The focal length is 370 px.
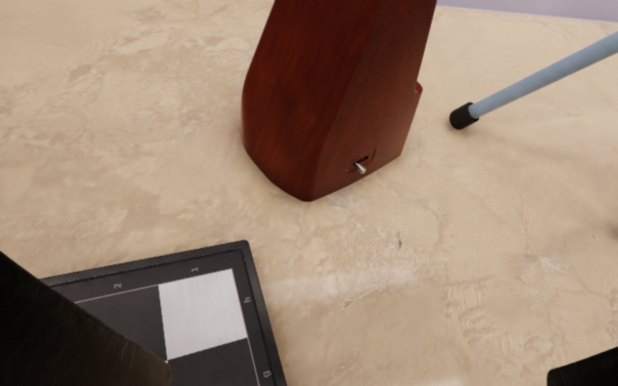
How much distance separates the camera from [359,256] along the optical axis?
0.24 m

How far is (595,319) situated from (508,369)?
0.08 m

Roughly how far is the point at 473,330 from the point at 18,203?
0.28m

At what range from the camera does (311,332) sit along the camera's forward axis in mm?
204

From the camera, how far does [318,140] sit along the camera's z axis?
0.21 m

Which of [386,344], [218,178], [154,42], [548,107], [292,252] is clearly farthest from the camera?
[548,107]

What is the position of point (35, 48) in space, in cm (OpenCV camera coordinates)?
(-21.2, -11.2, 28.8)

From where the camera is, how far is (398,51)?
0.651 feet

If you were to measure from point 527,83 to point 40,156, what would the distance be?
1.118 feet

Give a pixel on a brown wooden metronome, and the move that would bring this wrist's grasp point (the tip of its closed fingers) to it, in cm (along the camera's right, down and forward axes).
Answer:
[314,108], offset (-0.5, -8.3, 12.6)

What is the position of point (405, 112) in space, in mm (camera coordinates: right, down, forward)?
(64, -54, 250)

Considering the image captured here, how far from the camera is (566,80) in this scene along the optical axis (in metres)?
0.44

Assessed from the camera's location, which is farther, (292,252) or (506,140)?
(506,140)

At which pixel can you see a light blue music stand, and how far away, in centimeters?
(562, 69), 25.9 centimeters

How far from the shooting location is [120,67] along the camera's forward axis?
296 mm

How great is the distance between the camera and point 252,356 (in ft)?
0.56

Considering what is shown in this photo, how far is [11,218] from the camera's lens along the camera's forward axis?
206 millimetres

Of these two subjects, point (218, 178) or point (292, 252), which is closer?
point (292, 252)

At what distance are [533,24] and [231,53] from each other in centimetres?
43.8
